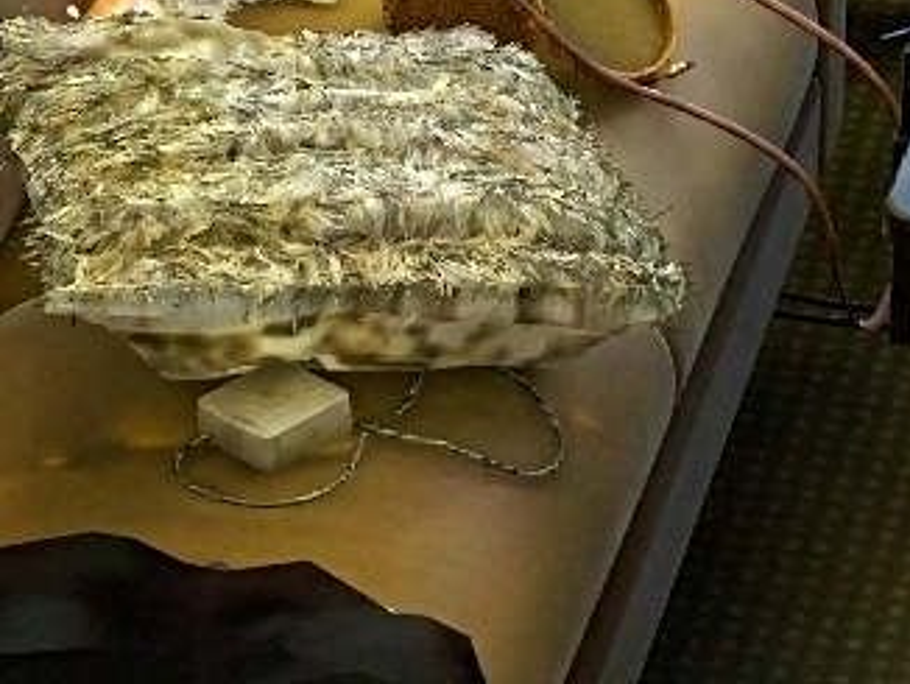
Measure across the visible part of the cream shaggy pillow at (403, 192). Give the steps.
Actual size ~ 43.1 cm
Opposite edges: (27, 192), (630, 192)
Size in pixels = 630 - 27 = 603 px
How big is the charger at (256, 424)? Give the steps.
Actual size ~ 9.1 cm
Opposite edges: (215, 446), (331, 384)
Size in pixels = sqrt((331 - 215)**2 + (446 - 384)**2) = 132 px
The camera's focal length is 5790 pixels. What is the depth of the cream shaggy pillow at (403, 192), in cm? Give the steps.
Depth = focal length * actual size / size in pixels = 5790 * 43.1 / 603 = 413.8 cm
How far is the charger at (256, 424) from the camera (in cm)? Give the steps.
Depth = focal length * actual size / size in pixels = 5790 * 9.1 / 132 = 399.2 cm
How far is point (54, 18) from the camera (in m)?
4.468
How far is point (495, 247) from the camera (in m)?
4.051
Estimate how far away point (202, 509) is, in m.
3.958
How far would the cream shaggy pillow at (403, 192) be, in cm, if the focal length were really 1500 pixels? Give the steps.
Depth = focal length * actual size / size in pixels = 1500 * 43.1 / 603 = 107.2 cm
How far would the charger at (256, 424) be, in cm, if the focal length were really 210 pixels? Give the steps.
Depth = focal length * actual size / size in pixels = 210 * 9.1 / 132 = 14.5 cm
